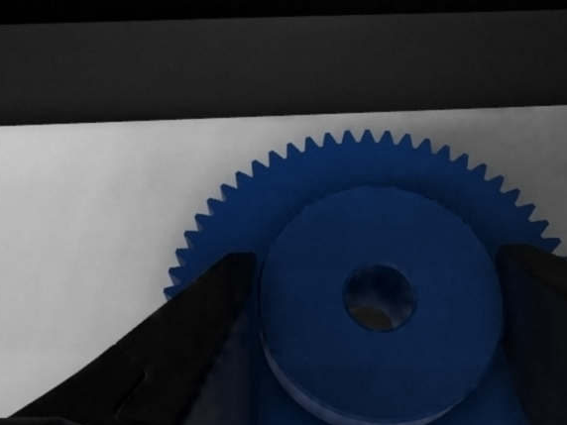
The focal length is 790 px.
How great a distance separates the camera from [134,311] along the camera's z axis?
0.476ft

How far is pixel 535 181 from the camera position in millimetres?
154

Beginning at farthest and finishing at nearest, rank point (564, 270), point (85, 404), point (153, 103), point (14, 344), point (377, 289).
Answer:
point (153, 103) > point (14, 344) > point (377, 289) > point (564, 270) > point (85, 404)

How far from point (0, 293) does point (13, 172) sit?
0.083 ft

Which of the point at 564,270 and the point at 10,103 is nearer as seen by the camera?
the point at 564,270

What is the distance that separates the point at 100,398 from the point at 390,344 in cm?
4.8

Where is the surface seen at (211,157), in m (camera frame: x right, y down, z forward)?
(-0.014, -0.011, 0.157)

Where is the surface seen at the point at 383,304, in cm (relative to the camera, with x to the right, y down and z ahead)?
(1.5, 1.4, 12.3)

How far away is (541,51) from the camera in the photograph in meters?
0.17

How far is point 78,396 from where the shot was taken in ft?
0.21

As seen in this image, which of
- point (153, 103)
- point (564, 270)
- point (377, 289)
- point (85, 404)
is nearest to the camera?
point (85, 404)

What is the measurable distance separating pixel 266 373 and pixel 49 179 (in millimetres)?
69

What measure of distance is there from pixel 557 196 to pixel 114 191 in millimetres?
86

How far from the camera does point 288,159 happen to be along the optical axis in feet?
0.41

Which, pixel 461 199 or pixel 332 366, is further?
pixel 461 199

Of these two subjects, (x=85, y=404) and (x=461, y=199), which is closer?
(x=85, y=404)

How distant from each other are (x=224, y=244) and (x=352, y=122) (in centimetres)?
5.2

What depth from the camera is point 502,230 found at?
12.1 centimetres

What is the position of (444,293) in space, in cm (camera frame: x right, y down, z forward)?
(2.1, 1.1, 10.6)

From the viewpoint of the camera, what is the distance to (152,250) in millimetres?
150

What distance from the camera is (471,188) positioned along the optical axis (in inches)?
4.86

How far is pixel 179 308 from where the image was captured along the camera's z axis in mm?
86

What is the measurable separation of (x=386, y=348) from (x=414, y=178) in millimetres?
32
